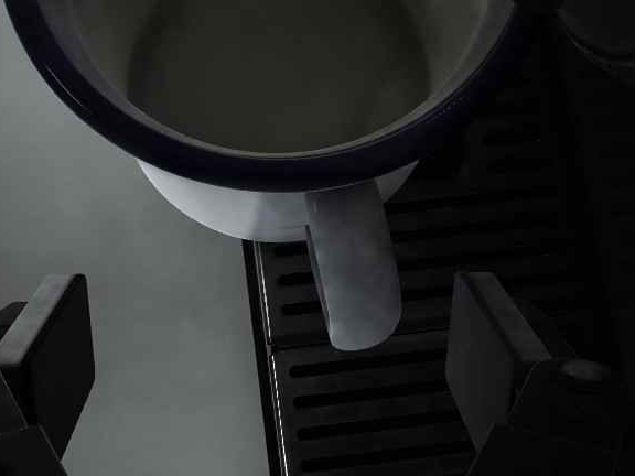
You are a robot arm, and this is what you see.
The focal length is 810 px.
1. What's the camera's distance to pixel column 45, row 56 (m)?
0.124
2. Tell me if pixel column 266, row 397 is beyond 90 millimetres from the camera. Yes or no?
Yes.
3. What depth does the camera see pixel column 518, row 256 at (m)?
0.220
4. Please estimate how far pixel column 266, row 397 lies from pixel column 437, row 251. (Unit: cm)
5.6
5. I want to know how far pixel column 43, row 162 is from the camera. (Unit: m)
0.285
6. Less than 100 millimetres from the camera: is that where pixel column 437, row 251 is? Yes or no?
No.
